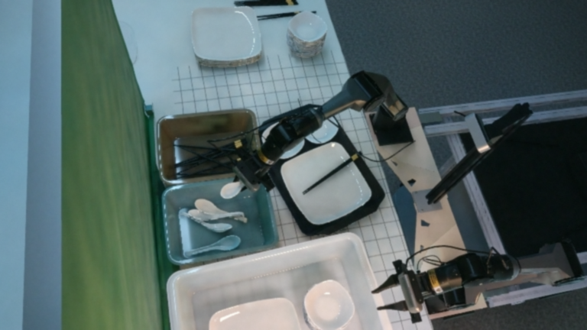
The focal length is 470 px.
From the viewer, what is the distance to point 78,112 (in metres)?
0.625

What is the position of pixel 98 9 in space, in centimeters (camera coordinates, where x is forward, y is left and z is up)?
(90.5, 37.5, 30.0)

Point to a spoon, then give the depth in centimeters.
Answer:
(232, 191), 130.1 centimeters

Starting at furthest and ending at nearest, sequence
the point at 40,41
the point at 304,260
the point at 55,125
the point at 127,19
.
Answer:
1. the point at 127,19
2. the point at 304,260
3. the point at 40,41
4. the point at 55,125

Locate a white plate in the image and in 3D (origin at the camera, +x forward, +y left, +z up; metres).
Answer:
(328, 193), at (1.472, -0.109, -0.090)

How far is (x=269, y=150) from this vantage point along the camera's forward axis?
1.185 metres

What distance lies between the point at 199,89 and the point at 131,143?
0.522m

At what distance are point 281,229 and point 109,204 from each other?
0.724 metres

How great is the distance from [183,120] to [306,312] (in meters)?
0.676

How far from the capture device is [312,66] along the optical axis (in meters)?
1.702

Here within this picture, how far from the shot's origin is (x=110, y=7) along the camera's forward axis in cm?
106.4

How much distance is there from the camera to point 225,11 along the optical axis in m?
1.704

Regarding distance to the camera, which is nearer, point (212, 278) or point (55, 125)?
point (55, 125)

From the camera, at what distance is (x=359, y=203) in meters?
1.458

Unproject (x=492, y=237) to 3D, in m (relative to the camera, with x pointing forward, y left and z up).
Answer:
(1.541, -0.653, -0.239)

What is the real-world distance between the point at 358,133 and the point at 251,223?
48.6 centimetres

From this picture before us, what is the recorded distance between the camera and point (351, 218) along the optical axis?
1.423m

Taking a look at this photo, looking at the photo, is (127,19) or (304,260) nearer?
(304,260)

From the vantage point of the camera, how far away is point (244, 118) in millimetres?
1492
